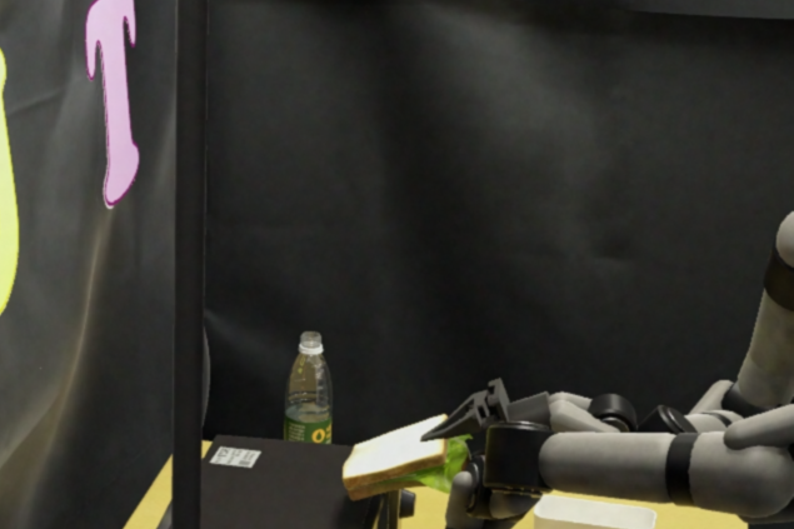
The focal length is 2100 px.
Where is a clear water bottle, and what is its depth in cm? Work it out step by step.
Pixel: (314, 390)
Endpoints: (286, 386), (332, 388)
Apparent size = √((332 − 286)² + (388 − 386)²) = 46 px
True size ≈ 6.1 cm
Depth = focal length × true size / apparent size = 2100 × 6.1 / 46 = 278.5 cm
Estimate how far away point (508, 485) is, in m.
1.865
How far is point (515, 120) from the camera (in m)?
3.210
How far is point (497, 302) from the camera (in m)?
3.347
